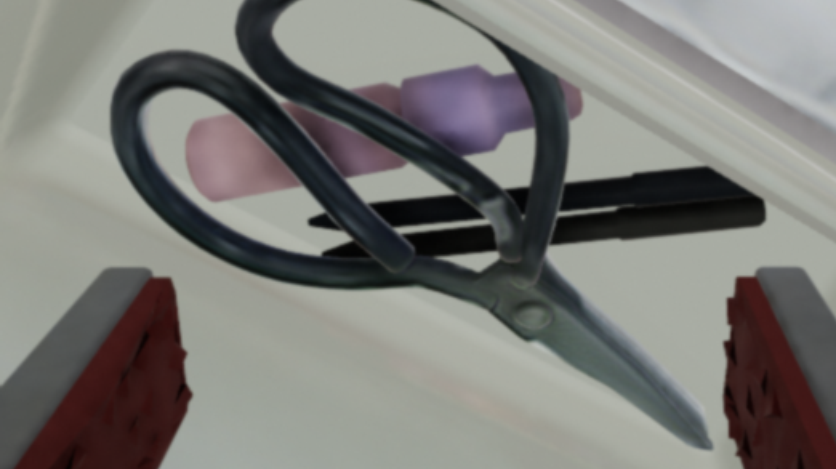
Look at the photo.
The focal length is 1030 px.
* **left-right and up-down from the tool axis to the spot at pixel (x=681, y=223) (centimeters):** 6 to the right, then 7 down
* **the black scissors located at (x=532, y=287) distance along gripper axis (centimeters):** 18
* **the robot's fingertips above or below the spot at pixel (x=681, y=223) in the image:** below
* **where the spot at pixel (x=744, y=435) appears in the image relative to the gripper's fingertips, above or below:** below
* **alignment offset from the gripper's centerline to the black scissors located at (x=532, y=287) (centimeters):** 1 to the right, then 9 down
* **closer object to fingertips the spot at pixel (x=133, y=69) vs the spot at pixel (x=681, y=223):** spot at pixel (x=133, y=69)
